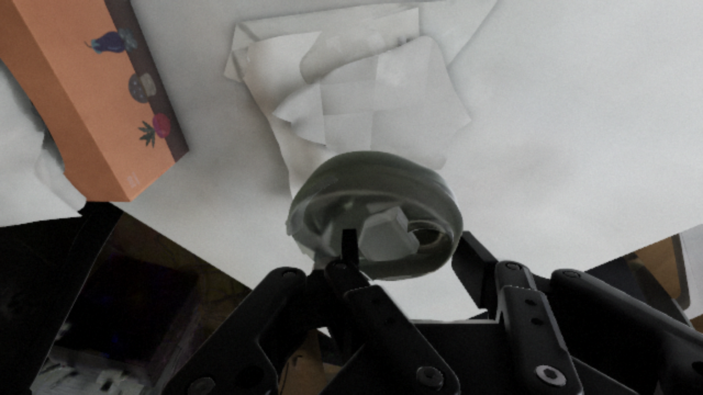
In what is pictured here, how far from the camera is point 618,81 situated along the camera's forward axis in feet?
1.057

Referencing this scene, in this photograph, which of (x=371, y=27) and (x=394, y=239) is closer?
(x=394, y=239)

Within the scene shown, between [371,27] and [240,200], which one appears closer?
[371,27]

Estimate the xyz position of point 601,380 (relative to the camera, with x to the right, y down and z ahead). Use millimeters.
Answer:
(58, 42, 73)

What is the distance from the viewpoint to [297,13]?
319 mm

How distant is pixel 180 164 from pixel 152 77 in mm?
126

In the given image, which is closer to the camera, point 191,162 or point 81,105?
point 81,105

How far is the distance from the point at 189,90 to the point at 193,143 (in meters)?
0.073

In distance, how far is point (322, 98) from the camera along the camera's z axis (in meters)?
0.313

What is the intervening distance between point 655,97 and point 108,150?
55.8 centimetres

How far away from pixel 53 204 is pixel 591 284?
1.348 ft

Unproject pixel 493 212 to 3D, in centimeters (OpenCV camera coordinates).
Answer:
(19.7, 2.1, 43.4)

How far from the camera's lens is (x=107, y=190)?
32.6 cm

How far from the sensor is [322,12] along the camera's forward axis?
0.311m

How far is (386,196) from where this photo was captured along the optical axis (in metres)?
0.150

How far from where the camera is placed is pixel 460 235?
0.153m

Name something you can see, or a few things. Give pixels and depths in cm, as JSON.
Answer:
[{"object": "orange tissue box", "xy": [91, 105], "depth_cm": 29.0}]

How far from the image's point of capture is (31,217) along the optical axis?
279 mm
